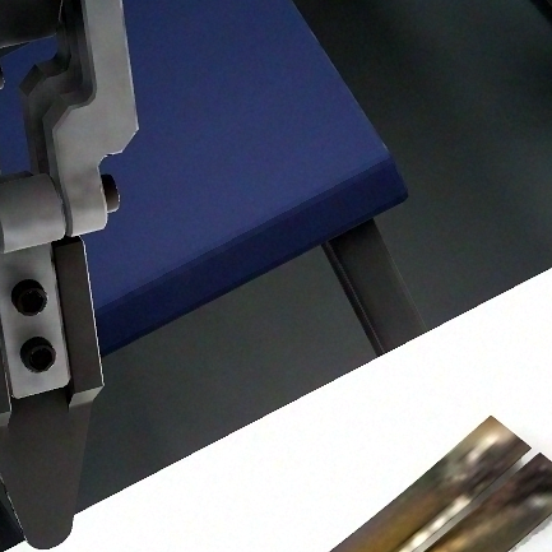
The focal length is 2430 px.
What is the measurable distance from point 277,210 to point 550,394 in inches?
25.63

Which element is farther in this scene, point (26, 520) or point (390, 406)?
point (390, 406)

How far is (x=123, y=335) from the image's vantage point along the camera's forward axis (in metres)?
1.157

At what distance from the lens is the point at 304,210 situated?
1148 millimetres

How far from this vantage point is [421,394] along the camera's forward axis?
0.518 m

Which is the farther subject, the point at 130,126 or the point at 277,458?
the point at 277,458

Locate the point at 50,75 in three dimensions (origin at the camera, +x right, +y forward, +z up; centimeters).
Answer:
(-3.4, 36.1, 3.0)

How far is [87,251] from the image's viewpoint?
3.893 ft

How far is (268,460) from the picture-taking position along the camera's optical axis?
0.522m

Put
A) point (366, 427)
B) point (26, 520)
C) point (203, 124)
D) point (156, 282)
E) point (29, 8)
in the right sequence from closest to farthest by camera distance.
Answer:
point (29, 8) → point (26, 520) → point (366, 427) → point (156, 282) → point (203, 124)

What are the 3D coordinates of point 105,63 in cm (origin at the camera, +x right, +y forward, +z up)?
(-2.5, 34.9, 3.1)

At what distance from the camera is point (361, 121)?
1.176 meters

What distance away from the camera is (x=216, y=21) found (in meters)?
1.321

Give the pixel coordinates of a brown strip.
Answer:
(418, 524)

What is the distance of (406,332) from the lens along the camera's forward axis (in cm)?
121.9

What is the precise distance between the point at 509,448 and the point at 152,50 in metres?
0.862

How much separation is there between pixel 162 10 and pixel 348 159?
24.5 cm

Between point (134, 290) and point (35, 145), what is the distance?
783 millimetres
